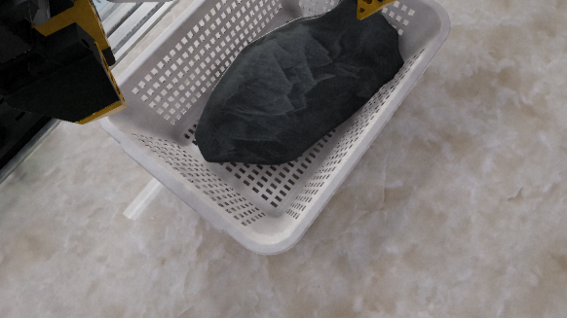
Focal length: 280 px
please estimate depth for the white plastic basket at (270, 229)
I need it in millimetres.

306 millimeters

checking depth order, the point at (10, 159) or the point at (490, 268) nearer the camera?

the point at (490, 268)

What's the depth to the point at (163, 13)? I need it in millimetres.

473 millimeters

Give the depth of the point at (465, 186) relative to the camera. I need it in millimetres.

368 millimeters

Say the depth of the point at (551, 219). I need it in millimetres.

350 millimeters

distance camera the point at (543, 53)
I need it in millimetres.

412 millimeters

